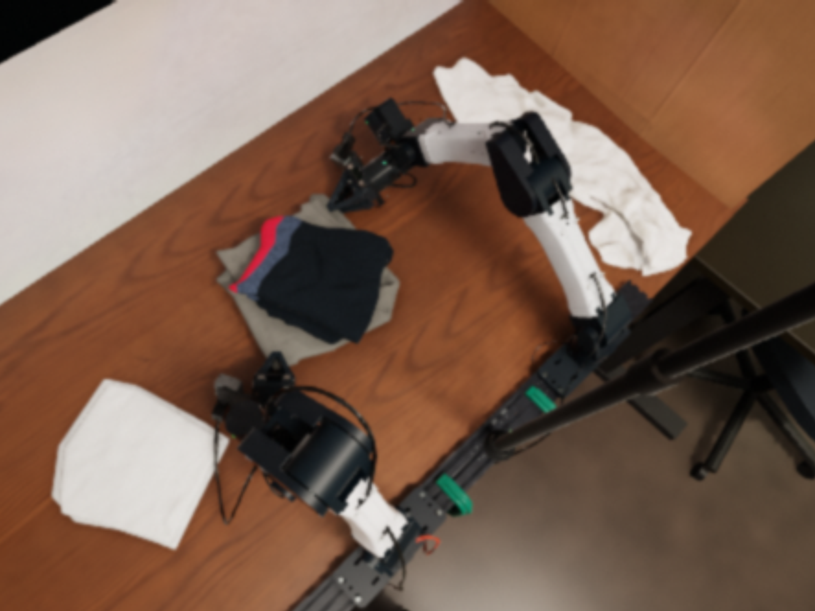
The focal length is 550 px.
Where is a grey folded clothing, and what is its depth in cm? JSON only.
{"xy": [284, 335], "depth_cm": 97.0}
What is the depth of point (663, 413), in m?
1.782
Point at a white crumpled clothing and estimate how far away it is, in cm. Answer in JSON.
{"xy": [466, 83], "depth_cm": 124.1}
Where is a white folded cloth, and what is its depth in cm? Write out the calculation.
Position in the image: (155, 457)
Edge pixels: (66, 434), (200, 499)
Span in the image = sqrt((200 - 66)^2 + (499 - 434)^2) = 149 px
True span: about 24.8 cm
Distance from the camera = focal length * true span / span in the image = 550 * 24.8 / 149 = 91.5 cm
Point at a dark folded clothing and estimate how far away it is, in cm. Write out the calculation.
Position in the image: (313, 265)
Edge pixels: (261, 246), (378, 301)
Span in the image = sqrt((378 - 261)^2 + (301 - 246)^2) = 129 px
True span: about 22.5 cm
Distance from the camera = focal length * true span / span in the image = 550 * 22.5 / 129 = 95.9 cm
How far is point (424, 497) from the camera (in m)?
0.922
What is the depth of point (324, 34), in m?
1.082
